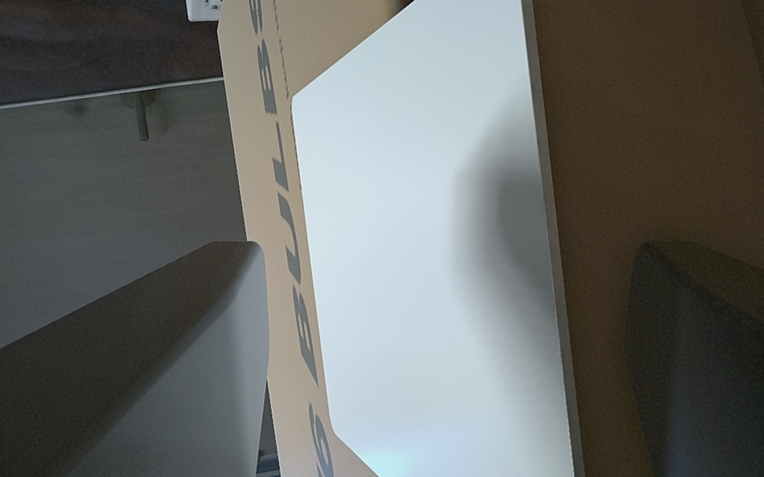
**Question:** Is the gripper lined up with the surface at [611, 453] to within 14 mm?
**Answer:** no

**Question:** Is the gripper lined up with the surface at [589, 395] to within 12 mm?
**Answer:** no

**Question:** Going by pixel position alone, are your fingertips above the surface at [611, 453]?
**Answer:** yes

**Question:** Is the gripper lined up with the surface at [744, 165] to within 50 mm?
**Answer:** yes

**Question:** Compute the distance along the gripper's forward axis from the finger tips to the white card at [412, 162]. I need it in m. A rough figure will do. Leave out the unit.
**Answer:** 0.02

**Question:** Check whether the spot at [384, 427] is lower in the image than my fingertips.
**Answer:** yes

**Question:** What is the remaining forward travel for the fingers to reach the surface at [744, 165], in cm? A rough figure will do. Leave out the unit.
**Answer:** 3

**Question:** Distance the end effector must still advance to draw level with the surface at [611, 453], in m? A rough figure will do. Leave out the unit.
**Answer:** 0.01

